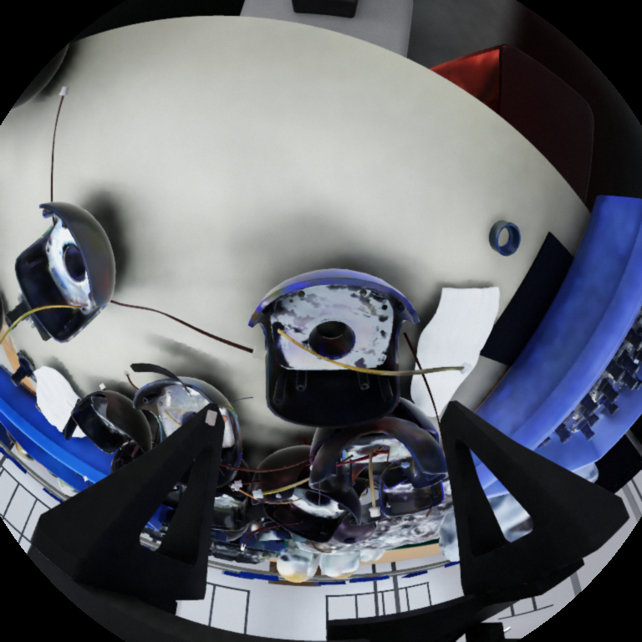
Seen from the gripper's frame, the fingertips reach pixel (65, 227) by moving 14.1 centimetres to the left, 7.9 centimetres up and 3.5 centimetres forward.
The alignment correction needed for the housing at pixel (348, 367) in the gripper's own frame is 0.5 centimetres to the right and 1.1 centimetres up.
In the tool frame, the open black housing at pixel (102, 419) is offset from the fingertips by 22.5 centimetres to the left, 9.9 centimetres down and 4.5 centimetres forward.
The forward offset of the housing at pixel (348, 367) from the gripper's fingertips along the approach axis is 1.6 centimetres.
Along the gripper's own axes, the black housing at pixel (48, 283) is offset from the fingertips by 19.1 centimetres to the left, 4.7 centimetres up and 4.2 centimetres forward.
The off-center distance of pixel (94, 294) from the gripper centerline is 11.4 centimetres to the left.
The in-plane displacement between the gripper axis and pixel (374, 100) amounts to 1.9 centimetres to the right and 12.2 centimetres up.
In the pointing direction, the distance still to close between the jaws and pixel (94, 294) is 2.3 centimetres.
